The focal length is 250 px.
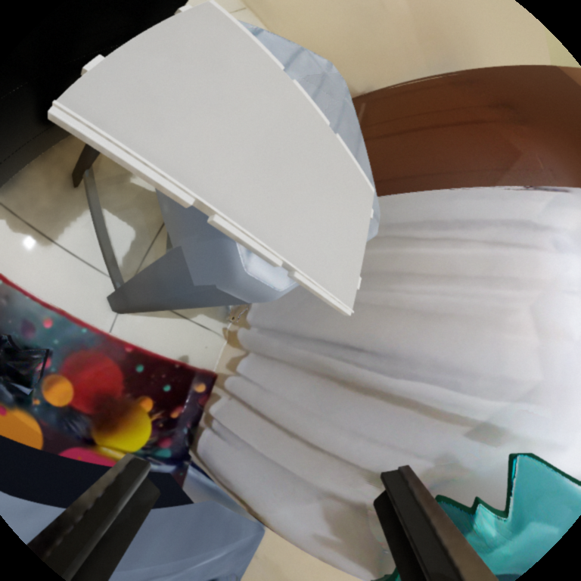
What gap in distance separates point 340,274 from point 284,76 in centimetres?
19.8

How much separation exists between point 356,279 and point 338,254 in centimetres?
4.5

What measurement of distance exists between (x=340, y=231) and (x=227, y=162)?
13.4 centimetres

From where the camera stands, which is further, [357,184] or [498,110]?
[498,110]

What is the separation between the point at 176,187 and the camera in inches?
4.58

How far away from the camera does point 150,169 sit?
0.341 feet

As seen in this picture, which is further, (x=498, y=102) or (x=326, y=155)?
(x=498, y=102)

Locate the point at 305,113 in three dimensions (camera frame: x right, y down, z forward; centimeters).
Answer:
(1.4, -16.2, 19.2)

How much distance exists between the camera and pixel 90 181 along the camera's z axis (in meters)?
0.31

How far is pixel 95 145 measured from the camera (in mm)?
82

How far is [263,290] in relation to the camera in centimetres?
18.0

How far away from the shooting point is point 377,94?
0.87 m

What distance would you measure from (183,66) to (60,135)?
1.536ft

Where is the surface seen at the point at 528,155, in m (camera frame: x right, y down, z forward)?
(0.571, -0.324, 0.350)

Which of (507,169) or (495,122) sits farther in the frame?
(495,122)

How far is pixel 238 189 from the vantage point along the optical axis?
14.6cm

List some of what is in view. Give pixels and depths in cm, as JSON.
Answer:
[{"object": "glossy black bag", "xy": [21, 377], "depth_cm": 27.1}, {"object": "white panel", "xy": [272, 140], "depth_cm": 16.5}, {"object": "grey plastic stool", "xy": [200, 270], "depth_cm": 18.5}]

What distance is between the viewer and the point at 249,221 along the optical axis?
0.506 feet
